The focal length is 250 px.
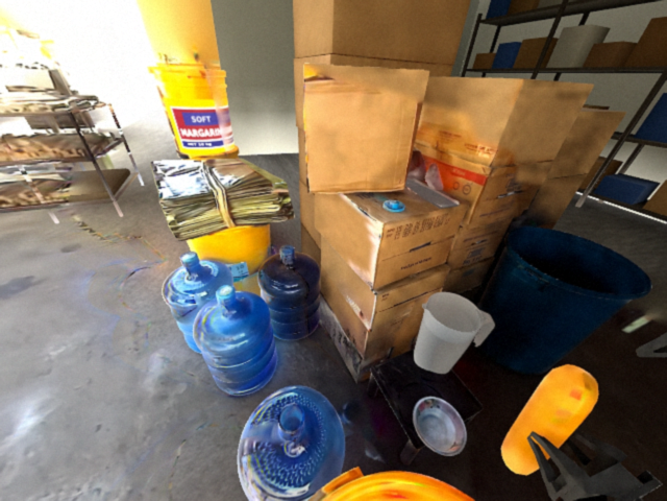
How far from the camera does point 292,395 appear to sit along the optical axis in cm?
65.2

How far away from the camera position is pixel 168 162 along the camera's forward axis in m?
1.08

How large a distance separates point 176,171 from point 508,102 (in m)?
1.14

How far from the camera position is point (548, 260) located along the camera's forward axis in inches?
45.70

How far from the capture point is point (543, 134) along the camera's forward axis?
0.68 meters

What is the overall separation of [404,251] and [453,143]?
373 mm

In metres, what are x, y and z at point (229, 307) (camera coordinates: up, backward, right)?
(-0.189, -0.818, -0.346)

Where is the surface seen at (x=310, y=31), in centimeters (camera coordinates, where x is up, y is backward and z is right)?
(83.0, -93.4, -8.9)

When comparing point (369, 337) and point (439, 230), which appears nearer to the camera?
point (439, 230)

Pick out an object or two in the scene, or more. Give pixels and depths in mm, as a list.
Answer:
- big blue drum [523, 289]: 932 mm
- plain brown carton [364, 150]: 670 mm
- white plastic pitcher [439, 335]: 765 mm
- orange rod [551, 418]: 322 mm

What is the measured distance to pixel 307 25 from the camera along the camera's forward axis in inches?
36.96

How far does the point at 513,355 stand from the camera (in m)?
1.07

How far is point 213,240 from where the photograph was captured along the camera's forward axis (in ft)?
3.48

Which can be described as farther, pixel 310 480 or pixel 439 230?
pixel 439 230

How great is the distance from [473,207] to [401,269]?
27.8 centimetres

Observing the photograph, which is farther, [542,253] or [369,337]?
[542,253]

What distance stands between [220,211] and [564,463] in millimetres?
1018

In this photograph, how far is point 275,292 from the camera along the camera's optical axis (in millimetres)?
996
